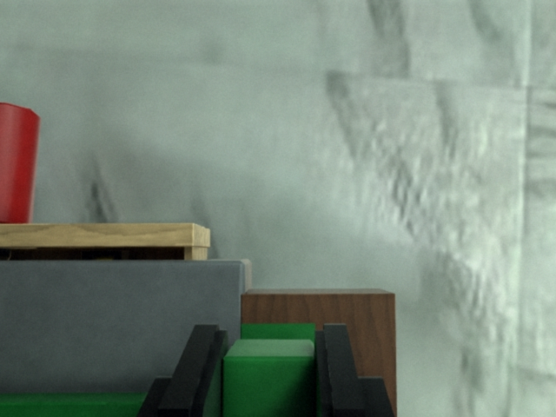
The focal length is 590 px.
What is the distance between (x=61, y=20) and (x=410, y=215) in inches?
7.06

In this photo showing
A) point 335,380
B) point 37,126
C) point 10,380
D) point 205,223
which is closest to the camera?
point 335,380

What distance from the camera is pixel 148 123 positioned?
26.3 cm

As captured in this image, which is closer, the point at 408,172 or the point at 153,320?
the point at 153,320

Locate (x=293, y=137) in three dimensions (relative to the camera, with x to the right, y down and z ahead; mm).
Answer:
(7, -32, 262)

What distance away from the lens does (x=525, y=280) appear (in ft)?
0.843

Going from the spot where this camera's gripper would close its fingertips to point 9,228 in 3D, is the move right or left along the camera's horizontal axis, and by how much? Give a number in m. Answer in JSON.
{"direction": "left", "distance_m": 0.078}

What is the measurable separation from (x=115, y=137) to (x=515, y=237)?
18.4 centimetres

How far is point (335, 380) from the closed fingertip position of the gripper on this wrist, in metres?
0.036

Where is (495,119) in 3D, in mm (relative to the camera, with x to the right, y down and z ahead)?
(98, -40, 262)

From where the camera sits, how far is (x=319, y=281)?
25.7 cm

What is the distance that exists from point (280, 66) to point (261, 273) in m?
0.093

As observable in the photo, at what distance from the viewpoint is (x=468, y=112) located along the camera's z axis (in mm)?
263

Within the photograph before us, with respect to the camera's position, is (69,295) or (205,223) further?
(205,223)

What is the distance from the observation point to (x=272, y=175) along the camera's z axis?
0.856 ft

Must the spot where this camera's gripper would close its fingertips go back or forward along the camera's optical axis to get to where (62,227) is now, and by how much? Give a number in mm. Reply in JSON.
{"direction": "forward", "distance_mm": 39}

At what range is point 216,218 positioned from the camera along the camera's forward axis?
259 millimetres

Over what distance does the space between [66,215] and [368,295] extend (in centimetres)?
14.9

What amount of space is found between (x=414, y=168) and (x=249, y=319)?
123mm

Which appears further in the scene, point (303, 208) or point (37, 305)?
point (303, 208)

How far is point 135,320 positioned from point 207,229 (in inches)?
1.85

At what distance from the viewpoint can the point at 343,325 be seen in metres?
0.131

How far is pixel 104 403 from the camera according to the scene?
16.0 centimetres

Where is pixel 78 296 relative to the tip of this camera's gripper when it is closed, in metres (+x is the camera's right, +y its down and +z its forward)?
(-0.057, -0.015, 0.036)

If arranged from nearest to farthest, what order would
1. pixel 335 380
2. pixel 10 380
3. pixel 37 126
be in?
pixel 335 380
pixel 10 380
pixel 37 126

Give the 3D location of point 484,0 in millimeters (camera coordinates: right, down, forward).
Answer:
(95, -96, 267)

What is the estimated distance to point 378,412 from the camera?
110 millimetres
